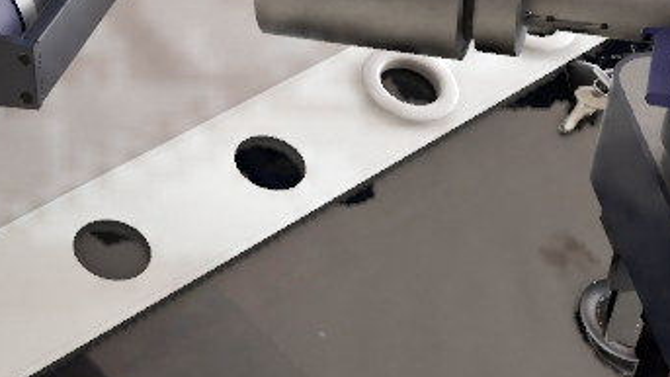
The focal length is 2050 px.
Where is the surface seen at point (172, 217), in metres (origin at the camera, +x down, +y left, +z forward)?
(0.017, 0.094, 1.200)

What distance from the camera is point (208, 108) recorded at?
4.137 feet

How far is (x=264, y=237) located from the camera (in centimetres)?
120.9

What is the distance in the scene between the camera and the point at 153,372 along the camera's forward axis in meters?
1.13

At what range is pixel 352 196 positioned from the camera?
125.7cm

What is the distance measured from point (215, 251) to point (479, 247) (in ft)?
0.56

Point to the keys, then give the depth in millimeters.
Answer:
(583, 84), 1376 millimeters

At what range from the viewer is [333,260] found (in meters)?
1.22

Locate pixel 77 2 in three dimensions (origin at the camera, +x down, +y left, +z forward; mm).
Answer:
(-81, 112, 899)

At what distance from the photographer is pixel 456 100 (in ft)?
4.35

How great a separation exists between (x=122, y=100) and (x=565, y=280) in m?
0.29

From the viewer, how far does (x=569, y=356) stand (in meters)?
1.22

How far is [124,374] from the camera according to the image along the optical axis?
3.681ft

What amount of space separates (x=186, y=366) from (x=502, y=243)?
0.769 ft
